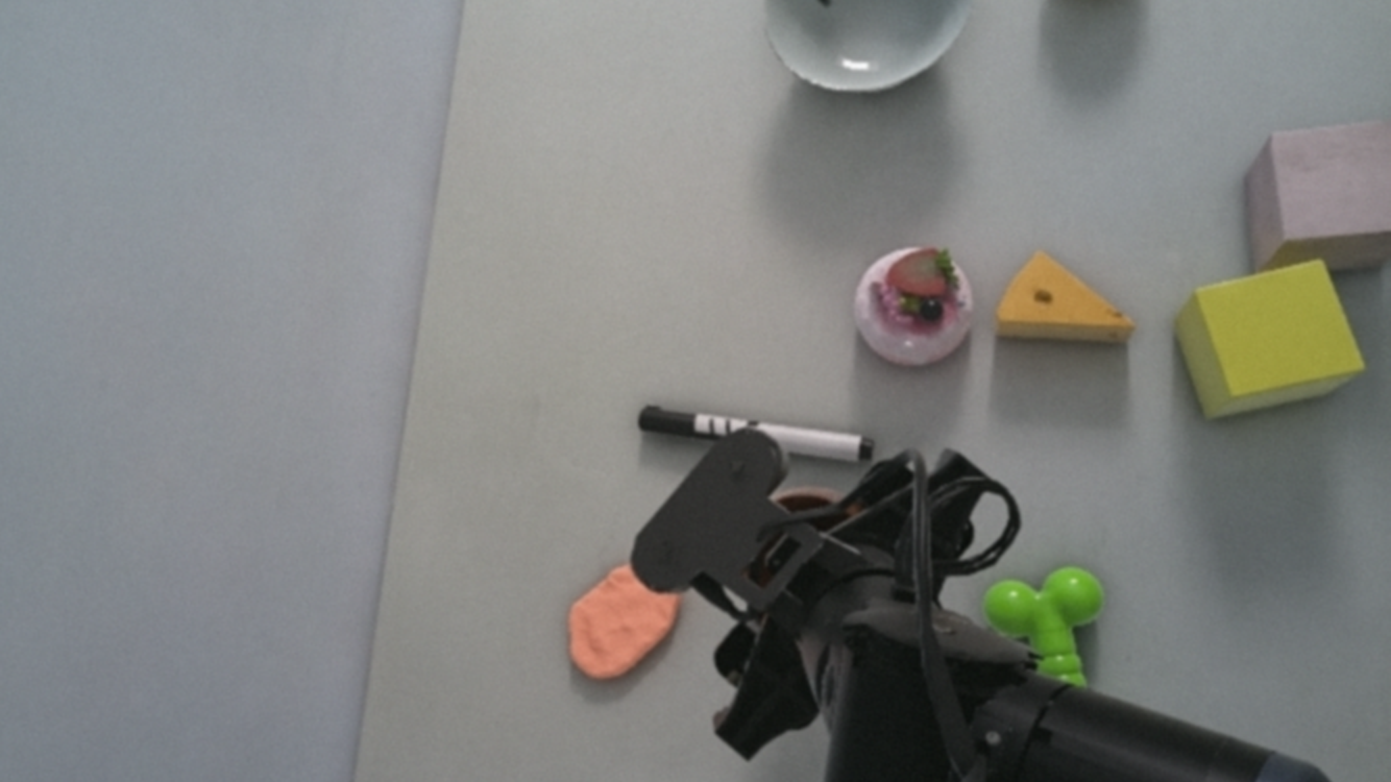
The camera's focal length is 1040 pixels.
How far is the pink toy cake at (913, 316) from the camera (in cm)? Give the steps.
Physical span ≈ 7.0 cm
Opposite edges: (913, 248), (913, 364)
Span in pixels = 364 − 248 = 116 px
Distance = focal length × physical span / span in pixels = 1040 × 7.0 / 116 = 62.8 cm
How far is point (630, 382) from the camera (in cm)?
69.6
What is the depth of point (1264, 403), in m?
0.557
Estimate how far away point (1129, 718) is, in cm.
27.0
